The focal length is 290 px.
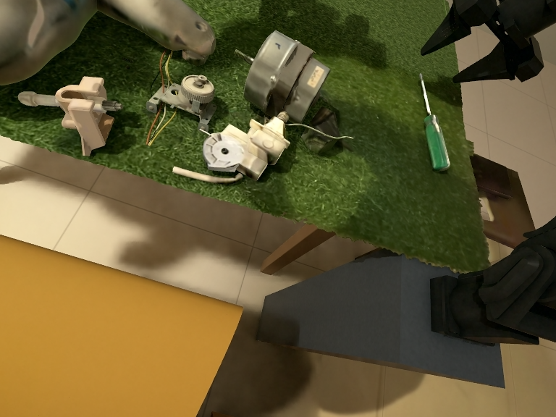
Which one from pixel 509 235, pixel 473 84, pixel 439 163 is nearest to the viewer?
pixel 439 163

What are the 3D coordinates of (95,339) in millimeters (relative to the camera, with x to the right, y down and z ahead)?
(-177, 127, 281)

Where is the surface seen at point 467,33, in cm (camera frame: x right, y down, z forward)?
(24.0, -22.2, 36.7)

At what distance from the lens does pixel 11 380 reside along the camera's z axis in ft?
0.86

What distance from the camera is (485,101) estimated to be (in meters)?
1.84

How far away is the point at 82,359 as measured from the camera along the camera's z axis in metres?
0.28

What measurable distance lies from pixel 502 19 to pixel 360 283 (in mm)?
389

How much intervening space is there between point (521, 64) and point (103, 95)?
542 millimetres

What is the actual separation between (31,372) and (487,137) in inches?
83.76

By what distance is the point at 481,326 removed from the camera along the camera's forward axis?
288 millimetres

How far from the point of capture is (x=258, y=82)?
0.32 m

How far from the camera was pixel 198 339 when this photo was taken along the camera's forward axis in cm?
30.3

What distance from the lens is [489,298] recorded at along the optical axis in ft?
0.85

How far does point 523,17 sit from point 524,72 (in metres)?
0.09

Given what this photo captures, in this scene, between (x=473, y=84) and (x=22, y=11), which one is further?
(x=473, y=84)

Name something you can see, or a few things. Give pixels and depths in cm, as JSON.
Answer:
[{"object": "gear mechanism", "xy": [195, 99], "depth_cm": 31.8}, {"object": "green screwdriver", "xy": [437, 162], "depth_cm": 41.3}, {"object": "white mechanical component", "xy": [255, 156], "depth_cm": 32.8}, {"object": "beige plastic housing", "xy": [90, 121], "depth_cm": 26.5}, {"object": "grey motor", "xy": [281, 80], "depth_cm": 30.9}, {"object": "bent white tube", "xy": [208, 179], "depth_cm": 31.2}]

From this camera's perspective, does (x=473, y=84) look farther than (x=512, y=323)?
Yes

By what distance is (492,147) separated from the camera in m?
1.69
